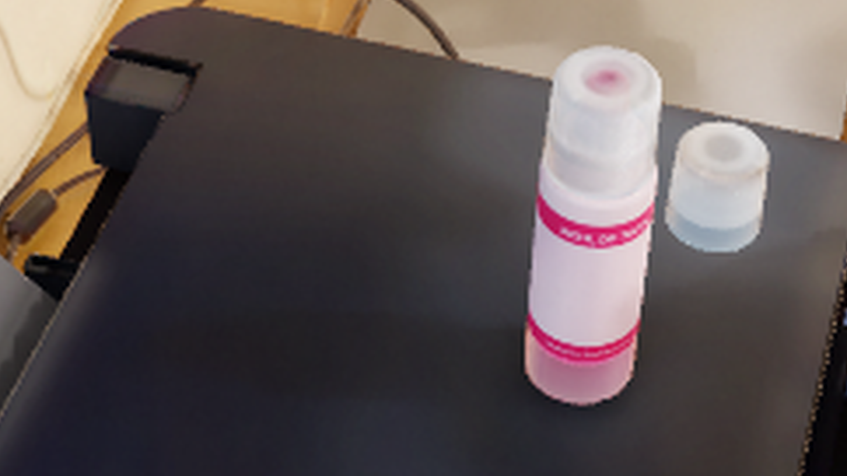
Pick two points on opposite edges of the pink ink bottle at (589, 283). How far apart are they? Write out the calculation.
Physical size ≈ 3.6 cm
Endpoints: (532, 279), (643, 288)
Apparent size = √((643 - 532)² + (288 - 279)²) = 111 px
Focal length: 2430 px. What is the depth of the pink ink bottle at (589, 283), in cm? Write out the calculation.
Distance from the camera = focal length × physical size / apparent size = 2430 × 3.6 / 111 = 78.8 cm
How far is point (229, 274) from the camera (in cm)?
85.3
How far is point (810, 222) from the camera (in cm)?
90.0
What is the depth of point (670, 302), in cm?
86.5
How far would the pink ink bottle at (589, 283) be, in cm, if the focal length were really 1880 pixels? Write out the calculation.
Distance from the camera = focal length × physical size / apparent size = 1880 × 3.6 / 111 = 61.0 cm
